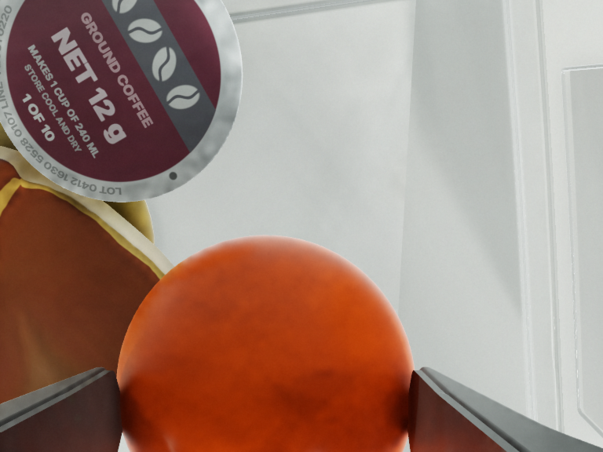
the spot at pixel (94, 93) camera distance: 0.132 meters
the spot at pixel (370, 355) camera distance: 0.099 meters
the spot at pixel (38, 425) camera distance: 0.073 meters
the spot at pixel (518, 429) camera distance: 0.064 meters
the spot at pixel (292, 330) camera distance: 0.095 meters
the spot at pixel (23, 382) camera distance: 0.168 meters
